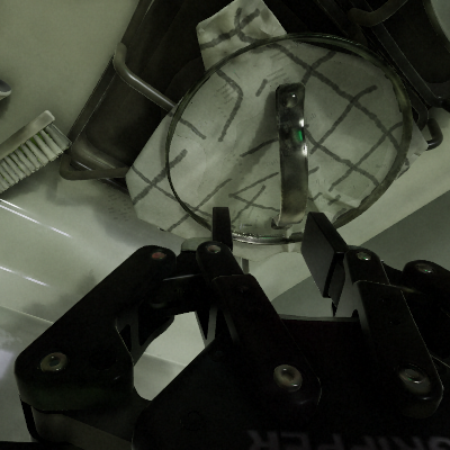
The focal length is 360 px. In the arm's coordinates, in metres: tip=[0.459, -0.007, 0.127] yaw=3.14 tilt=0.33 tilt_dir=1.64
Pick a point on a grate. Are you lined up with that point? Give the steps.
Grate: pixel (68, 155)
Spot straight below the gripper: (248, 137)
Error right in the image: about -0.136 m
Error up in the image: about -0.054 m
Image right, in the arm's axes = (cos(yaw), sin(yaw)) = (cos(3.14), sin(3.14)) = (-1.000, 0.002)
Image up, in the arm's axes = (-sin(yaw), cos(yaw)) = (-0.002, -1.000)
Move = error right * image right + error up * image up = -0.136 * (-1.000, 0.002) + (-0.054) * (-0.002, -1.000) = (0.136, 0.054) m
Target = tip + move = (0.459, -0.007) + (0.136, 0.054) = (0.595, 0.047) m
Distance to move = sqrt(0.136^2 + 0.054^2) = 0.146 m
Lined up (within 0.02 m)? 0.146 >= 0.02, so no
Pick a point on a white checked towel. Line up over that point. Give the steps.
White checked towel: pixel (168, 215)
Spot straight below the gripper: (248, 137)
Error right in the image: about -0.052 m
Error up in the image: about -0.080 m
Image right, in the arm's axes = (cos(yaw), sin(yaw)) = (cos(3.14), sin(3.14)) = (-1.000, 0.002)
Image up, in the arm's axes = (-sin(yaw), cos(yaw)) = (-0.002, -1.000)
Move = error right * image right + error up * image up = -0.052 * (-1.000, 0.002) + (-0.080) * (-0.002, -1.000) = (0.052, 0.080) m
Target = tip + move = (0.459, -0.007) + (0.052, 0.080) = (0.511, 0.073) m
Distance to move = sqrt(0.052^2 + 0.080^2) = 0.095 m
Lined up before the move (within 0.02 m)? 0.095 >= 0.02, so no
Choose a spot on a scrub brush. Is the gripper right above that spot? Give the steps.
Scrub brush: pixel (30, 150)
Spot straight below the gripper: (248, 137)
Error right in the image: about -0.153 m
Error up in the image: about -0.036 m
Image right, in the arm's axes = (cos(yaw), sin(yaw)) = (cos(3.14), sin(3.14)) = (-1.000, 0.002)
Image up, in the arm's axes = (-sin(yaw), cos(yaw)) = (-0.002, -1.000)
Move = error right * image right + error up * image up = -0.153 * (-1.000, 0.002) + (-0.036) * (-0.002, -1.000) = (0.153, 0.036) m
Target = tip + move = (0.459, -0.007) + (0.153, 0.036) = (0.612, 0.029) m
Distance to move = sqrt(0.153^2 + 0.036^2) = 0.157 m
Lined up (within 0.02 m)? 0.157 >= 0.02, so no
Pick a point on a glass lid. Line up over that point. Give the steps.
Glass lid: pixel (347, 131)
Spot straight below the gripper: (248, 137)
Error right in the image: about 0.062 m
Error up in the image: about 0.007 m
Image right, in the arm's axes = (cos(yaw), sin(yaw)) = (cos(3.14), sin(3.14)) = (-1.000, 0.002)
Image up, in the arm's axes = (-sin(yaw), cos(yaw)) = (-0.002, -1.000)
Move = error right * image right + error up * image up = 0.062 * (-1.000, 0.002) + 0.007 * (-0.002, -1.000) = (-0.062, -0.007) m
Target = tip + move = (0.459, -0.007) + (-0.062, -0.007) = (0.397, -0.014) m
Distance to move = sqrt((-0.062)^2 + (-0.007)^2) = 0.062 m
Lined up before the move (within 0.02 m)? 0.062 >= 0.02, so no
